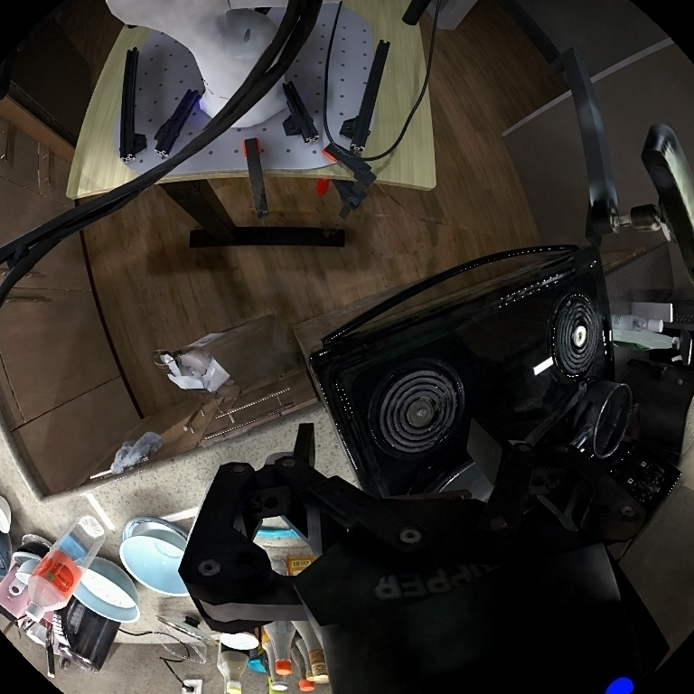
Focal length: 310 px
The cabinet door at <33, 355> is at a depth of 59.3 cm.
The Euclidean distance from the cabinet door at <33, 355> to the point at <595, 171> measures 131.2 cm.
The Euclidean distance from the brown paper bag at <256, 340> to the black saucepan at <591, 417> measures 95.0 cm.
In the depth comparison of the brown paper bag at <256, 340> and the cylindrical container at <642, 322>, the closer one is the cylindrical container.
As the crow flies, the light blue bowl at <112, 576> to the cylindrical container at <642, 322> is 140.1 cm.
